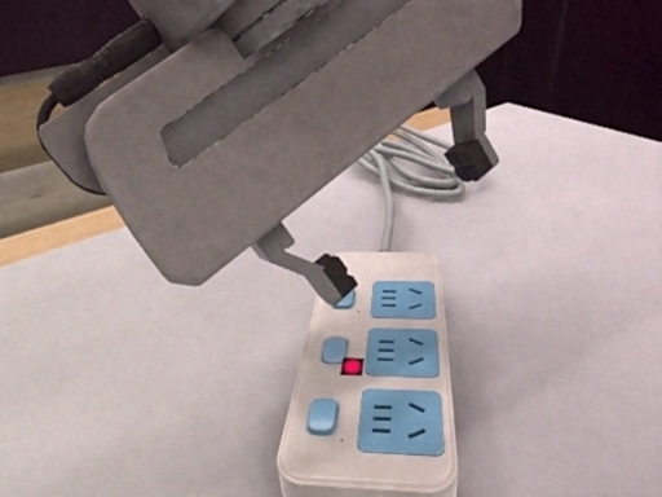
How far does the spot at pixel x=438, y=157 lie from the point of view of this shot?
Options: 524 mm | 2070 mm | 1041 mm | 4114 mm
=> 524 mm
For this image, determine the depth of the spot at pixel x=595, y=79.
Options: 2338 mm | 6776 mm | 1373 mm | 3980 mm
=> 1373 mm
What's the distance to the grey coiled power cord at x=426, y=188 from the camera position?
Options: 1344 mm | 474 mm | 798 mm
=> 474 mm
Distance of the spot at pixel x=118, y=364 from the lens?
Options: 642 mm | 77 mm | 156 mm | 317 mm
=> 317 mm
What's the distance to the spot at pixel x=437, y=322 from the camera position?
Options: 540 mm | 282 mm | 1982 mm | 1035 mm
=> 282 mm
